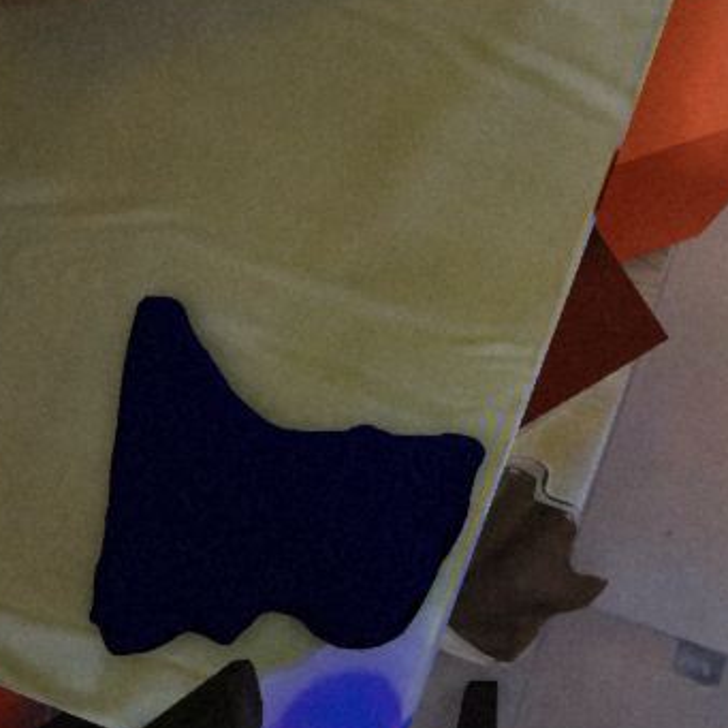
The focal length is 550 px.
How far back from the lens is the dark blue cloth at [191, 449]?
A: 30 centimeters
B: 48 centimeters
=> A
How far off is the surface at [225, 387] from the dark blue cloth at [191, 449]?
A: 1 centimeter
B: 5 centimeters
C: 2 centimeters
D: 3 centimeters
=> D
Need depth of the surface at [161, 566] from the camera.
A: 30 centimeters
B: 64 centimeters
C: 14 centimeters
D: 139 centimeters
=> A
